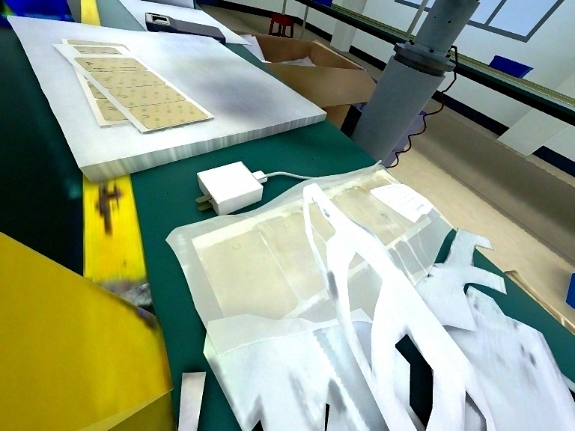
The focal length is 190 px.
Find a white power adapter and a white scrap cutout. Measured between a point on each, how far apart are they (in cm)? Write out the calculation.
White power adapter: at (221, 194), depth: about 18.7 cm
White scrap cutout: at (460, 264), depth: about 20.4 cm
Difference across the image: about 26.4 cm
Depth difference = 20.4 - 18.7 = 1.7 cm
Distance = sqrt(difference across the image^2 + depth difference^2) = sqrt(26.4^2 + 1.7^2) = 26.5 cm
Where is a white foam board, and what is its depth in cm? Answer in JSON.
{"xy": [244, 107], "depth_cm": 31.1}
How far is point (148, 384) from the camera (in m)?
0.087
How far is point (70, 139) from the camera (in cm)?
19.2
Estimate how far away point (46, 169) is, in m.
0.192
